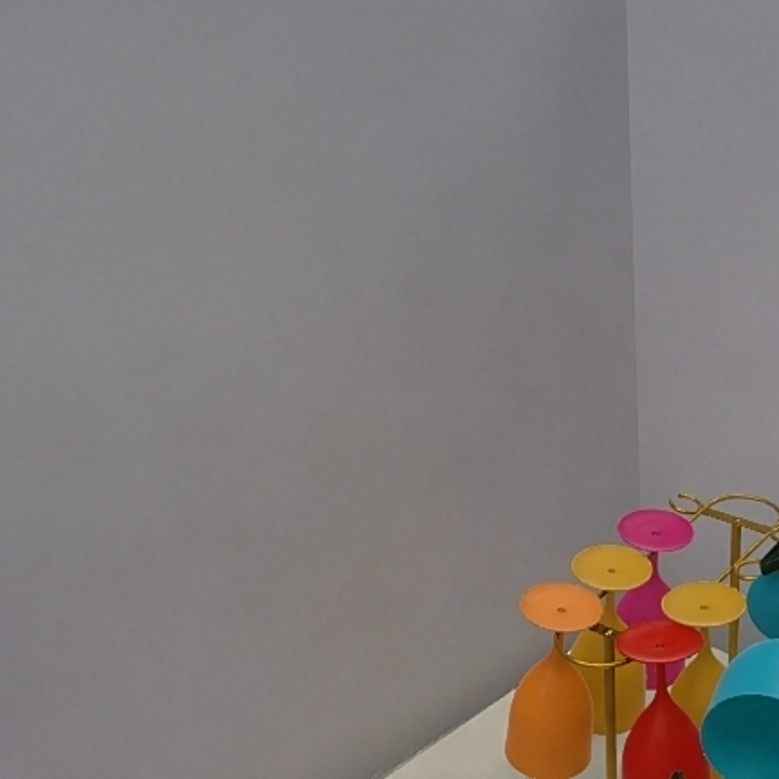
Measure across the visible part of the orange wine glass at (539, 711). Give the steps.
Physical size ≈ 7.5 cm
Edge pixels: (510, 711), (592, 711)
Size in pixels = 592 − 510 = 82 px
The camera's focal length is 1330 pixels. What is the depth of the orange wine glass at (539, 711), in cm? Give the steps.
Distance from the camera = focal length × physical size ÷ size in pixels = 1330 × 7.5 ÷ 82 = 121.6 cm
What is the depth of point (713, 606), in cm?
118.0
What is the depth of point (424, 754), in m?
1.536
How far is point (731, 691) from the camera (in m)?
0.875
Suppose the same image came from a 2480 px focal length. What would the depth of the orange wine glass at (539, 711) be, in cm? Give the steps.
Distance from the camera = focal length × physical size ÷ size in pixels = 2480 × 7.5 ÷ 82 = 226.8 cm
